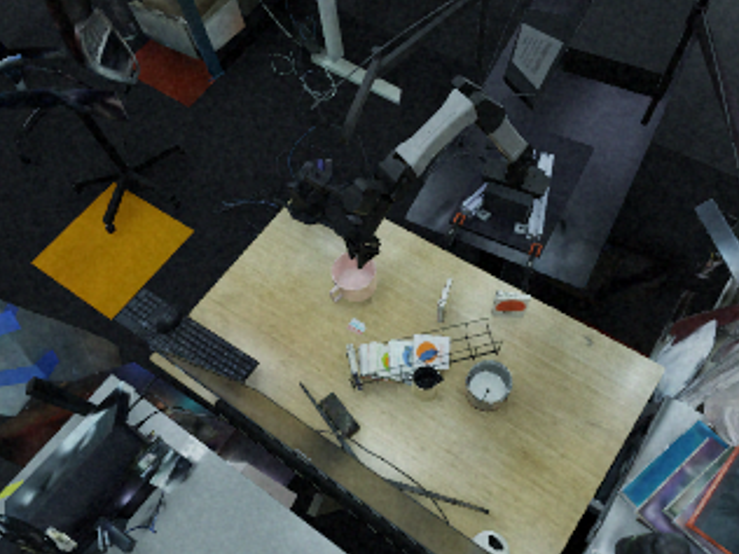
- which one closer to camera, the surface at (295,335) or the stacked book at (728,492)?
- The stacked book at (728,492).
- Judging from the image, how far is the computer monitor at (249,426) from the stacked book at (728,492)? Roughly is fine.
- About 3 ft.
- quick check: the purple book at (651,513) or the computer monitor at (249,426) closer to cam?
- The computer monitor.
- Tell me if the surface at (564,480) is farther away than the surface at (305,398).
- No.
